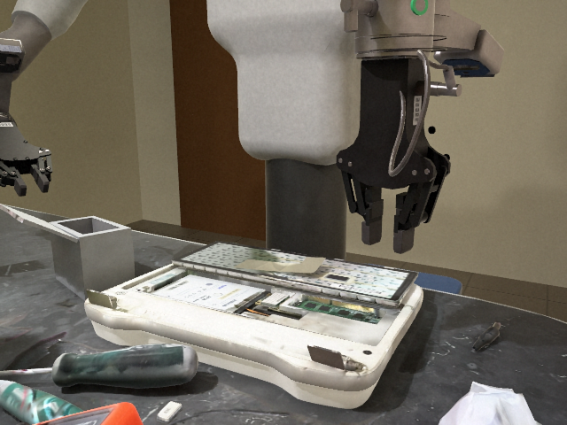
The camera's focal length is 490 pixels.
* **lens-to-white loose keycap seen at [169, 413] distance (millimeters):** 336
* **distance camera to the flat patterned panel seen at [399, 284] (millimeters):** 491
* **the green grey screwdriver seen at [152, 361] depth (from camera) (millimeters):** 355
* **less depth (the point at [315, 273] vs the point at [538, 355]):** point at [538, 355]
* **camera depth of the point at [312, 413] (millimeters):** 341
* **the grey cardboard box seen at [89, 243] distance from viewpoint (millimeters):** 511
* **the point at [311, 422] range from camera (millimeters):** 331
* **camera depth of the point at [269, 117] (millimeters):** 692
